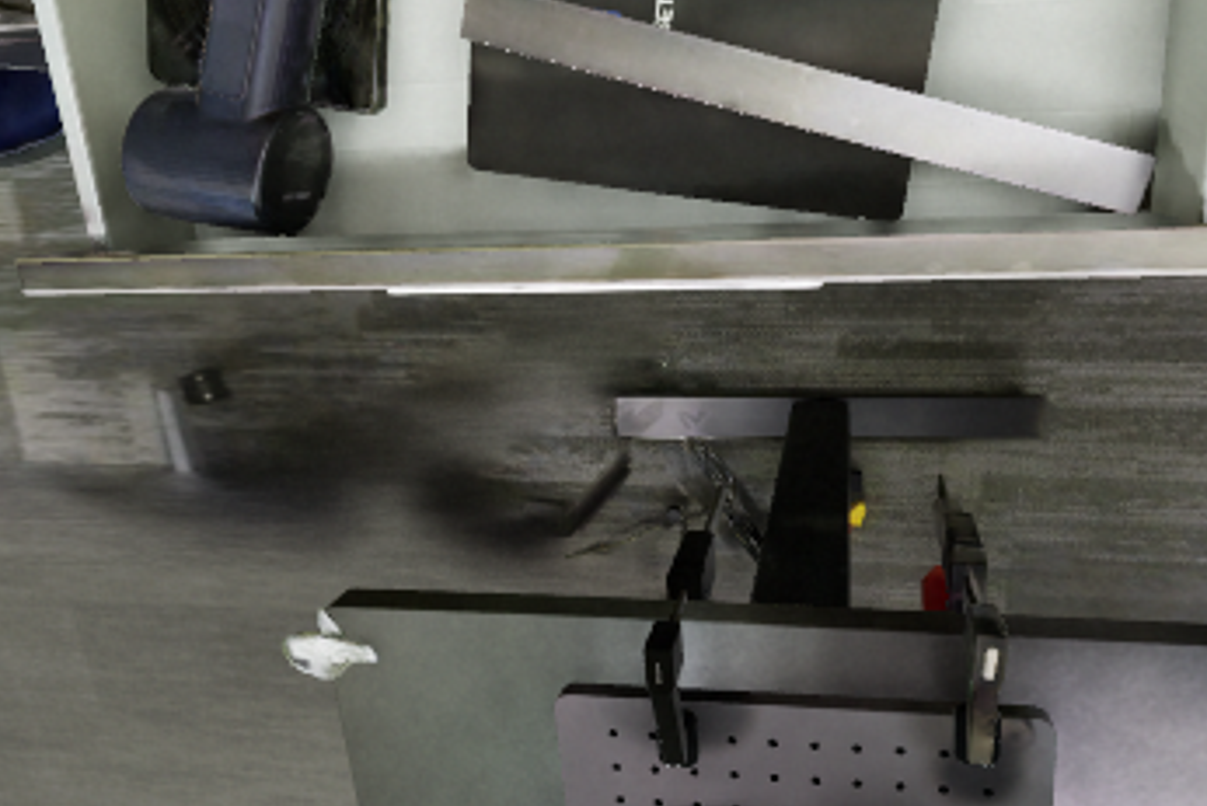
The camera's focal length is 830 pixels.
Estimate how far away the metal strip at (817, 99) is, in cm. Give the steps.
Physical size ≈ 30.5 cm
Opposite edges: (464, 6), (1147, 186)
Apparent size = √((1147 - 464)² + (186 - 6)²) = 706 px
Distance = focal length × physical size / apparent size = 830 × 30.5 / 706 = 35.9 cm
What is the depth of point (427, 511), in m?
1.44
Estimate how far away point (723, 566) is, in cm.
137.1
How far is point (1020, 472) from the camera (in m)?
1.25
